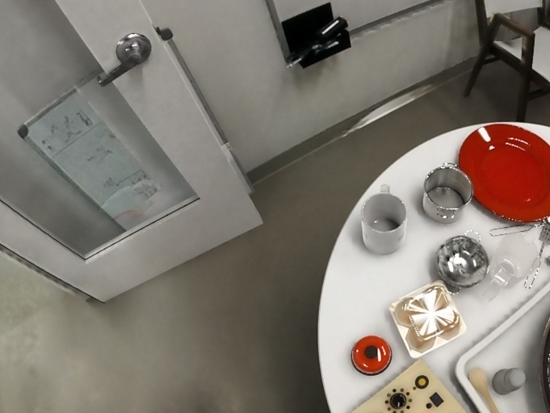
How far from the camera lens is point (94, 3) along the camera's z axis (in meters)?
0.699

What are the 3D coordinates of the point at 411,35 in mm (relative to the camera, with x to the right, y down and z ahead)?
(619, -784, 1486)

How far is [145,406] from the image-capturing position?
1330 millimetres

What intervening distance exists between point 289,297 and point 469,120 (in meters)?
1.242

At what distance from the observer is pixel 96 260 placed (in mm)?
1390

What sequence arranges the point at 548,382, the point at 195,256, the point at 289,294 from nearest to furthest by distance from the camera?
1. the point at 548,382
2. the point at 289,294
3. the point at 195,256

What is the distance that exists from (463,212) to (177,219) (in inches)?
41.64

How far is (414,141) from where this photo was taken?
66.00 inches

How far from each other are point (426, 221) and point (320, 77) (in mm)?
975

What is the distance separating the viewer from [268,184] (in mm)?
1758

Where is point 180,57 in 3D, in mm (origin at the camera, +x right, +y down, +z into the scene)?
(-311, -492, 1127)

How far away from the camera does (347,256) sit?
2.270 ft

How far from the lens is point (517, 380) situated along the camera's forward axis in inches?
16.87

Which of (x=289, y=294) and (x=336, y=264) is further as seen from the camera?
(x=289, y=294)

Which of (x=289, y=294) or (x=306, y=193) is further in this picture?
(x=306, y=193)

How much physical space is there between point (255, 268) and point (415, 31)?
4.226 feet

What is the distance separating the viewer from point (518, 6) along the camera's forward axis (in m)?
1.327
